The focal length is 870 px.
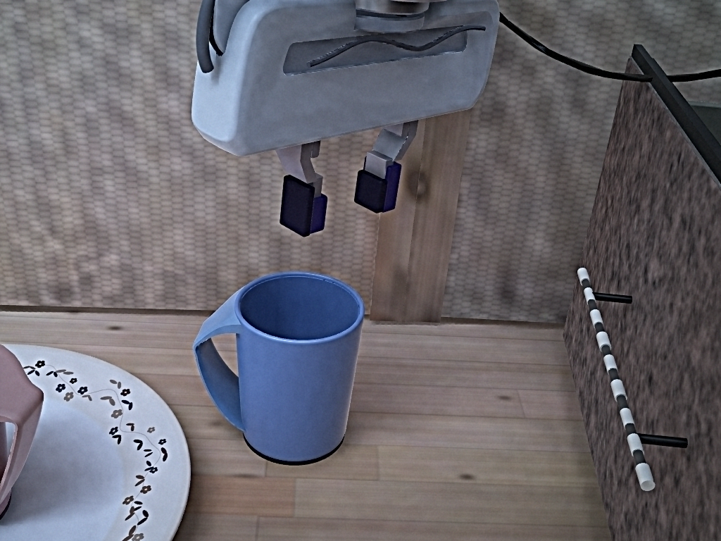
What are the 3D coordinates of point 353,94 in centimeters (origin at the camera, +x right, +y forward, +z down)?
(-0.4, 45.8, -9.3)

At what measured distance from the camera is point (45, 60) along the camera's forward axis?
1.892ft

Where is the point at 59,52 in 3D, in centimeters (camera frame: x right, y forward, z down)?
(-20.0, 57.4, -14.4)

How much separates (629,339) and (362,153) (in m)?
0.243

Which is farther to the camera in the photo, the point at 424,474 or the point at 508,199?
the point at 508,199

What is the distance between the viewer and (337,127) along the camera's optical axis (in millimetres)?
459

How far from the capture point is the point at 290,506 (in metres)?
0.525

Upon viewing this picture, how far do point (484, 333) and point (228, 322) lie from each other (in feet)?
0.840

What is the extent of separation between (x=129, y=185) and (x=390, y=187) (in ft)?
0.692

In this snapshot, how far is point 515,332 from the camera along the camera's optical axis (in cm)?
70.7

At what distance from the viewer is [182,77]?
58.9 cm

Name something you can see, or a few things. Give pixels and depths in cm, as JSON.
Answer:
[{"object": "blue mug", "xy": [300, 379], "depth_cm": 51.5}]

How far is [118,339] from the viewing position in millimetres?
657

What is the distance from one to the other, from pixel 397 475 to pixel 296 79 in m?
0.266

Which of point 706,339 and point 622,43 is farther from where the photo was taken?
point 622,43

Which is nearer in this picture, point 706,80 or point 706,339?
point 706,339

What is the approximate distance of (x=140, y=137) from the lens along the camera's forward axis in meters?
0.609

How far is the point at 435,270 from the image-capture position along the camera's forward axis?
2.223 ft
